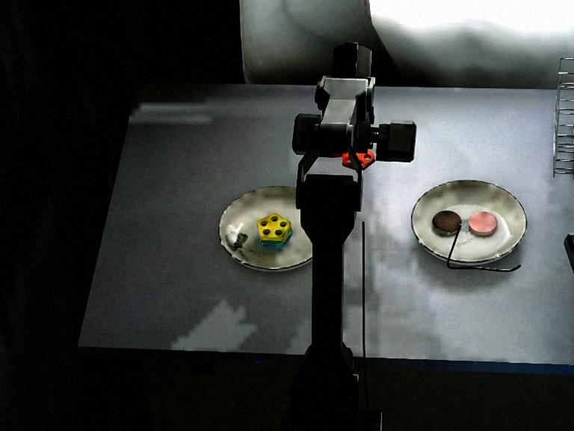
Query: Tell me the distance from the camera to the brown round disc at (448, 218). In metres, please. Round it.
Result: roughly 2.3 m
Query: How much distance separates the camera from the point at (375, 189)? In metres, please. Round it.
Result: roughly 2.4 m
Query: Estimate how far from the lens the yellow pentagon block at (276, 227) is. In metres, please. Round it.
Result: roughly 2.3 m
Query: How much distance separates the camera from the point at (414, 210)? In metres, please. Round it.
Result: roughly 2.3 m
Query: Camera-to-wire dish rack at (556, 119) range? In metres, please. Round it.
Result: roughly 2.4 m
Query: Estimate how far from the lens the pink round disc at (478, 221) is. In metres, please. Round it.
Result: roughly 2.3 m
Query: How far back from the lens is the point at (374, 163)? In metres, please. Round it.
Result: roughly 2.4 m
